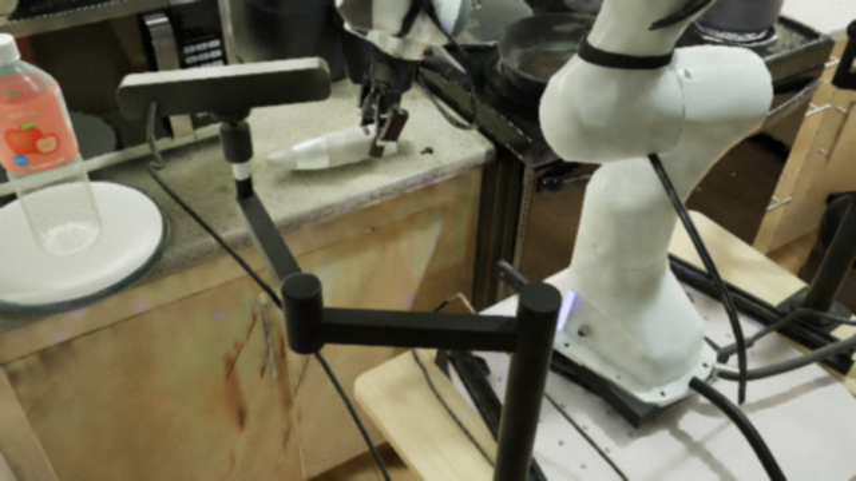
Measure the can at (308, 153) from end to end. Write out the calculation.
Physical size ≈ 17.2 cm
Endpoints: (266, 162), (372, 141)
Apparent size = √((372 - 266)² + (162 - 141)²) = 108 px
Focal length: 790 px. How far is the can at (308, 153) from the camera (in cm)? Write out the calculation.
Depth = focal length × physical size / apparent size = 790 × 17.2 / 108 = 125.8 cm
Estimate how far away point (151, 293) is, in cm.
117.2
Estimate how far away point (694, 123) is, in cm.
80.6
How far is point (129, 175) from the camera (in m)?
1.251
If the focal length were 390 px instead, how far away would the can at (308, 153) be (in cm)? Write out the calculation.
Depth = focal length × physical size / apparent size = 390 × 17.2 / 108 = 62.1 cm
